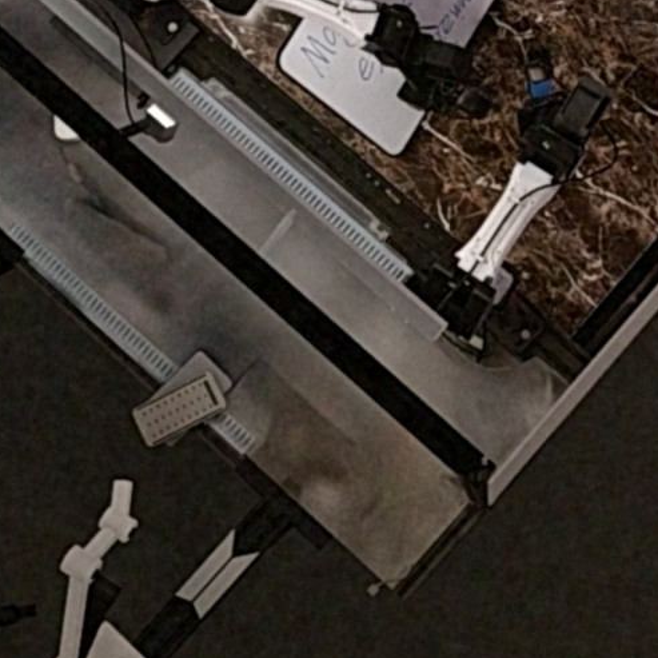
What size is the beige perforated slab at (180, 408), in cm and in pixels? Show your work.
Actual size ≈ 14.6 cm
Edge pixels: (140, 429), (220, 388)
Apparent size = √((220 − 140)² + (429 − 388)²) = 90 px
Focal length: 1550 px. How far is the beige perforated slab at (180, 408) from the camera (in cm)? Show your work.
Depth = focal length × actual size / apparent size = 1550 × 14.6 / 90 = 251.4 cm
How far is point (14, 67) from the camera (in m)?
1.70
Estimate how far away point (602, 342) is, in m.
2.58
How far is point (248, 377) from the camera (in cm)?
255.7
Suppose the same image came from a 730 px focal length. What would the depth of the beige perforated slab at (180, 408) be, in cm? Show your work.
Depth = focal length × actual size / apparent size = 730 × 14.6 / 90 = 118.4 cm
